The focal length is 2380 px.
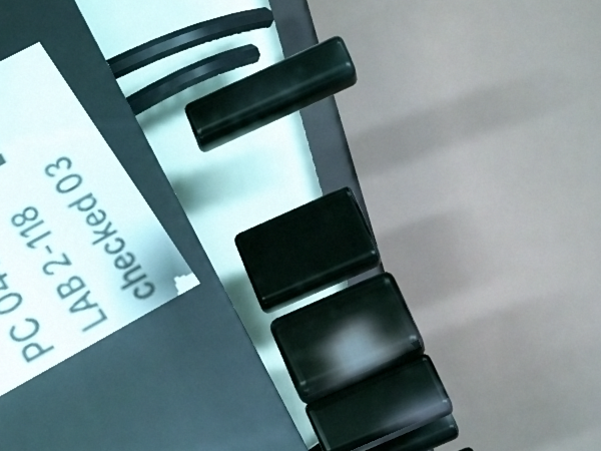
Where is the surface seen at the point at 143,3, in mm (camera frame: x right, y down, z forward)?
(-40, -56, 603)

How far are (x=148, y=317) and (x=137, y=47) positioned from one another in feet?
0.230

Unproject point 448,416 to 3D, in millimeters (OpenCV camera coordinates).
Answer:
(33, 42, 526)

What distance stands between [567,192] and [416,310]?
0.047 metres

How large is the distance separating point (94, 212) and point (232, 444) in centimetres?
6.1

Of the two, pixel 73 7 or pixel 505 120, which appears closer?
pixel 73 7

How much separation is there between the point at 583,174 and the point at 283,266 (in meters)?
0.085

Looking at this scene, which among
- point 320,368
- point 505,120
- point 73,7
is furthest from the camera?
point 505,120

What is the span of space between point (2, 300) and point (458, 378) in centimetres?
11.1

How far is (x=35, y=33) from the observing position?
54.3 cm

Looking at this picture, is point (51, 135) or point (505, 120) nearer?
point (51, 135)

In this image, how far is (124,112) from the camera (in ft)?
1.760

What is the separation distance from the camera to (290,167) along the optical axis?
1.926 feet

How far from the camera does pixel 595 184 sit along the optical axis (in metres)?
0.573

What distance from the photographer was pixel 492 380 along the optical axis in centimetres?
56.0

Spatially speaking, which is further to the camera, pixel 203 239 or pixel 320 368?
pixel 203 239

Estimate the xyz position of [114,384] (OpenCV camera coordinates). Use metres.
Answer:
(-0.041, 0.035, 0.519)

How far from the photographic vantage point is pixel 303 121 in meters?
0.585

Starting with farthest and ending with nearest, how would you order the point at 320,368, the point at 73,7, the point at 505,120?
the point at 505,120 > the point at 73,7 > the point at 320,368

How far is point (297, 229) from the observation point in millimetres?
536

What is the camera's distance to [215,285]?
1.720 ft

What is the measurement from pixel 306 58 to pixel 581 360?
0.330 ft

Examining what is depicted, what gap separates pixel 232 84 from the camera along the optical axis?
0.529m
